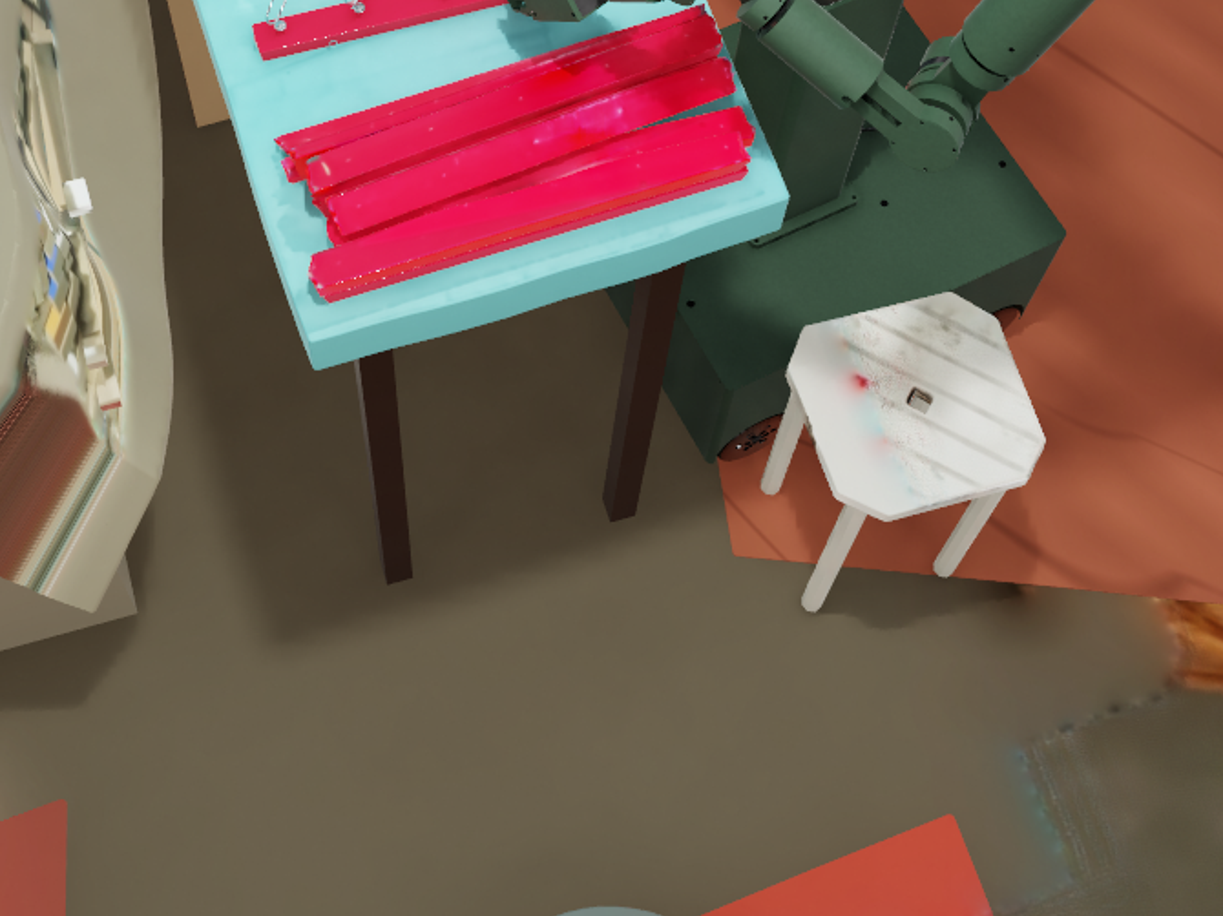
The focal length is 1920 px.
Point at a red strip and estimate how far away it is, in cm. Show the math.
Position in the image: (391, 146)
Edges: (306, 180), (717, 32)
Size in the image = √((717 - 306)² + (180 - 32)²) = 437 px
Physical size ≈ 46.8 cm
Distance from the camera = focal length · physical size / size in the image = 1920 · 46.8 / 437 = 205.6 cm
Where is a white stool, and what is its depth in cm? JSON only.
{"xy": [847, 389], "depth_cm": 251.7}
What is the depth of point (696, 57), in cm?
205.3
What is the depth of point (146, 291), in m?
2.431
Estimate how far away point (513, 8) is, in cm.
204.6
